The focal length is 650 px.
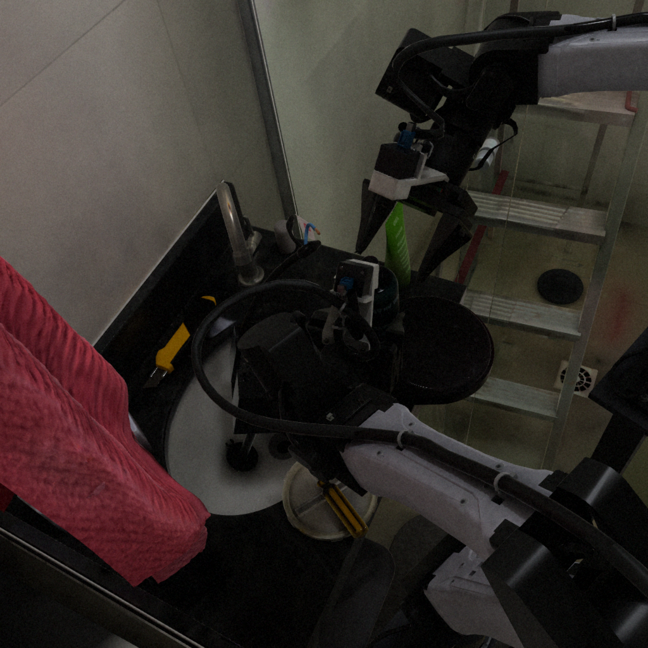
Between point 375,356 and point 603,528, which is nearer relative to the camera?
point 603,528

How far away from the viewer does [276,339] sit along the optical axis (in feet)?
1.807

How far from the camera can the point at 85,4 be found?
0.704 metres

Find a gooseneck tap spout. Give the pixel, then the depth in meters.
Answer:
[230, 225], 0.804 meters

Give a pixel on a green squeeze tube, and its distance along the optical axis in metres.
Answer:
(399, 266), 0.951 metres

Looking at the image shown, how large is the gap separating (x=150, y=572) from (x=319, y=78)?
108.4 cm

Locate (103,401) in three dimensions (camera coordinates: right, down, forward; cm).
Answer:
(-12.0, 4.2, 35.2)

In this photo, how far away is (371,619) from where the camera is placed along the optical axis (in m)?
1.136

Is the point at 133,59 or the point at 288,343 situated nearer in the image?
the point at 288,343

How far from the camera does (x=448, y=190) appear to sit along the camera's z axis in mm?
656

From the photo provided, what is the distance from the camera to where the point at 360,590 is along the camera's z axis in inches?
45.90

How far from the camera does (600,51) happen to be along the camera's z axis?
56.2cm

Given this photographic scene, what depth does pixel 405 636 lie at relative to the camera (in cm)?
69.0

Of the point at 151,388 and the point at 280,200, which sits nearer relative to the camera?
the point at 151,388

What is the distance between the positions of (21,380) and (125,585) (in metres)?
0.496

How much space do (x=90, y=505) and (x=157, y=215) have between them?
669mm

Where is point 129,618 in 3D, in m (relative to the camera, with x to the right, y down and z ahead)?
(-0.360, 0.545, 1.198)

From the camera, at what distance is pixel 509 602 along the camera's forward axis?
344 mm

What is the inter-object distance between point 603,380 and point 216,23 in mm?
727

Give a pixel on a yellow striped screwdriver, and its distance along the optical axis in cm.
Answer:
(355, 527), 75.1 cm
